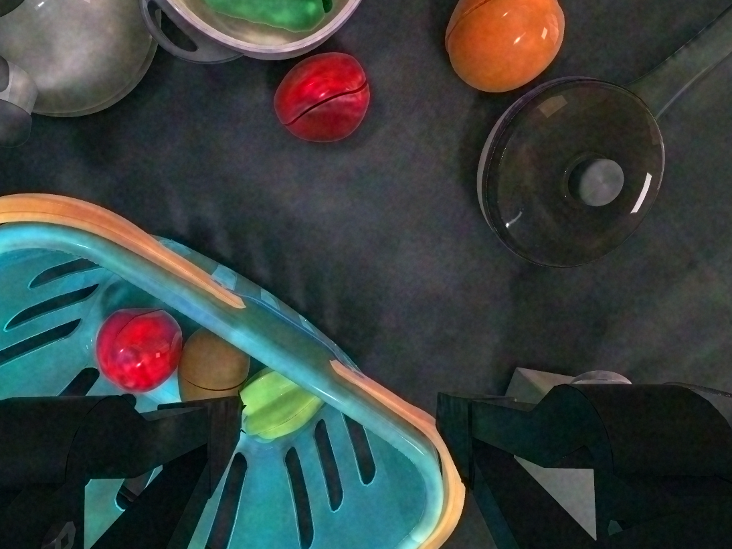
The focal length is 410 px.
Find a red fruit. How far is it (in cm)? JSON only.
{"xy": [154, 346], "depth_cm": 25.2}
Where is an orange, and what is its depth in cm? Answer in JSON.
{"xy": [514, 29], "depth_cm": 20.6}
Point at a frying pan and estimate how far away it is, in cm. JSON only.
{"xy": [653, 92], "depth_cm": 25.2}
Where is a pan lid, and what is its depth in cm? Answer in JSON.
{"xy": [536, 186], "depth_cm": 24.5}
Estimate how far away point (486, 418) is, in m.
0.100
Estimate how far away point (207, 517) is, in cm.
27.0
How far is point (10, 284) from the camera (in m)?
0.178
